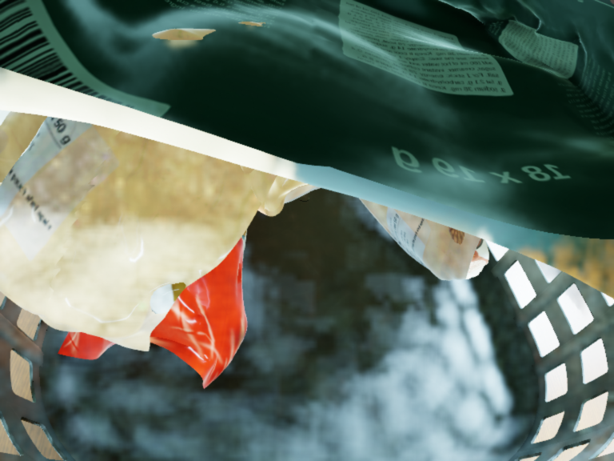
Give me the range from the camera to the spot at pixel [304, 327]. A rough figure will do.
approximately 13 cm

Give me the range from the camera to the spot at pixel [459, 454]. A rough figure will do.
approximately 9 cm

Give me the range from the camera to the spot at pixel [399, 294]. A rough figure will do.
approximately 16 cm

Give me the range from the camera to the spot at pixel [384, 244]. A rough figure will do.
approximately 18 cm

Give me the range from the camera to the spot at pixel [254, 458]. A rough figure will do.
approximately 9 cm

